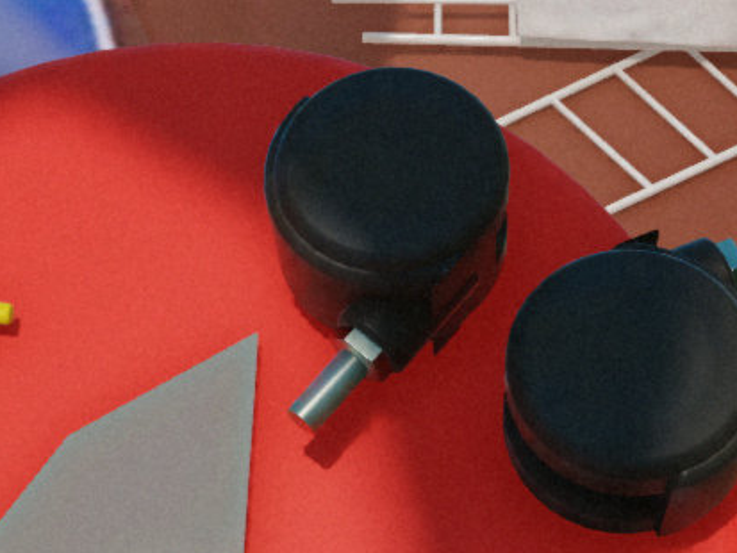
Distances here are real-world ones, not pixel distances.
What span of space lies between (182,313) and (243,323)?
0.014 meters

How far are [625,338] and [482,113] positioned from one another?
0.060 m

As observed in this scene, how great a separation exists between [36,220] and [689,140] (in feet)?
1.875

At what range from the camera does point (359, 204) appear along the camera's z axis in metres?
0.371

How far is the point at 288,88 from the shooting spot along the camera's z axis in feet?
1.431

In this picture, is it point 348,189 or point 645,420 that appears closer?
point 645,420

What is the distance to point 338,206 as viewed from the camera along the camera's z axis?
0.371 metres

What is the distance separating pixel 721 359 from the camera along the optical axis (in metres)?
0.352

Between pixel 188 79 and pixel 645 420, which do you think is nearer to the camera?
pixel 645 420

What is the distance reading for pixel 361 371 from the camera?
376mm

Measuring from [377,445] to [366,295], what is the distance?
0.039 meters

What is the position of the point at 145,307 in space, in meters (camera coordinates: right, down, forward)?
(-0.051, 0.007, 0.412)

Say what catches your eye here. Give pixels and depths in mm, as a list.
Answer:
- caster [366, 193]: 371 mm
- white wire rack [546, 100]: 950 mm

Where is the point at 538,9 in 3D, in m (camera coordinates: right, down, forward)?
(0.088, -0.139, 0.947)

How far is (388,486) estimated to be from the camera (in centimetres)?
39.0

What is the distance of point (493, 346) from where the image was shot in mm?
403

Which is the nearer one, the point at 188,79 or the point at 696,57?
the point at 188,79

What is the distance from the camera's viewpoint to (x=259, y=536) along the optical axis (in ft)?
1.267
